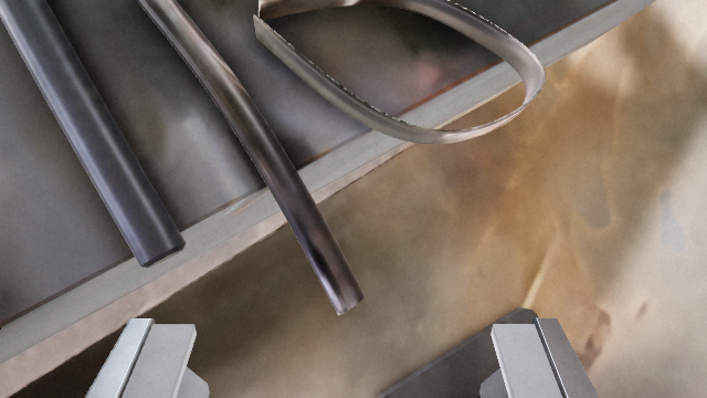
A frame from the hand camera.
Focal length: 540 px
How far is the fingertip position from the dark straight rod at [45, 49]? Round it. That's about 0.22 metres.
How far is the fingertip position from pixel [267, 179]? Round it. That's about 0.17 metres.
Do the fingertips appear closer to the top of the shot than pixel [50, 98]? No.
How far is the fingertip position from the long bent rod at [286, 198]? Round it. That's about 0.16 metres.
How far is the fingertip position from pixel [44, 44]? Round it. That's about 0.22 metres.
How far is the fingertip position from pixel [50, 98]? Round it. That's about 0.21 metres.
